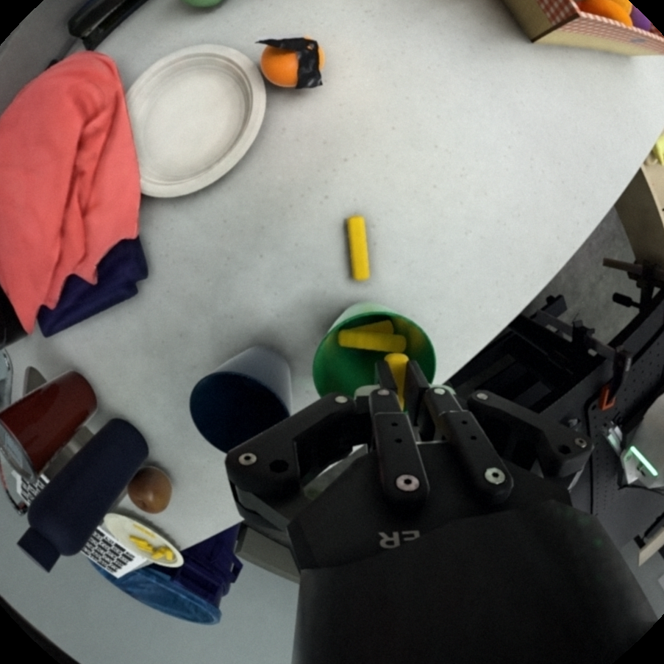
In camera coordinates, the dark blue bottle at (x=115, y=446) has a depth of 274 millimeters.
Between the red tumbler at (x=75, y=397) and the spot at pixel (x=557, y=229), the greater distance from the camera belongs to the red tumbler at (x=75, y=397).
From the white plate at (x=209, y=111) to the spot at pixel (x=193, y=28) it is 118 millimeters.
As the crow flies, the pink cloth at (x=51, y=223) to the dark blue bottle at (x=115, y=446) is 255 millimeters.
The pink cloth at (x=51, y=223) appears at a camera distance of 189 millimeters.
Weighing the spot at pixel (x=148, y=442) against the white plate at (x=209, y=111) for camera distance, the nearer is the white plate at (x=209, y=111).
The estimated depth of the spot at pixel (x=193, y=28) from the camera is 168 millimeters.
